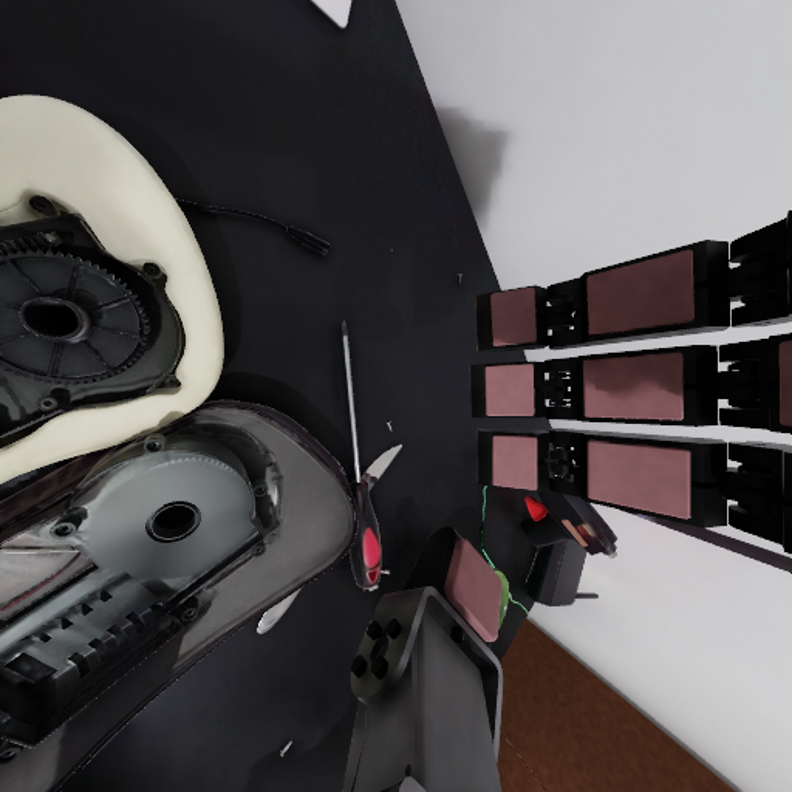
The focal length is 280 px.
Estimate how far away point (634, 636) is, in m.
0.839
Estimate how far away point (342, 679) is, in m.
0.311
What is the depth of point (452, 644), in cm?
8.0
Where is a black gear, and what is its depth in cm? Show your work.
Location: (92, 308)
Edges: (75, 259), (75, 385)
Span in the image = 385 - 259 = 126 px
Real span ≈ 6.4 cm
Distance = focal length · real span / span in the image = 280 · 6.4 / 126 = 14.2 cm
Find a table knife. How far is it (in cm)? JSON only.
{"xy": [376, 467], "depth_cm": 30.3}
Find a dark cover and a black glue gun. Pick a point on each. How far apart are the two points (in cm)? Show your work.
Dark cover: at (237, 535), depth ≈ 19.6 cm
Black glue gun: at (562, 515), depth ≈ 37.4 cm
Difference across the image ≈ 33.4 cm
Depth difference = 37.4 - 19.6 = 17.8 cm
Total distance = √(difference across the image² + depth difference²) = √(33.4² + 17.8²) = 37.8 cm
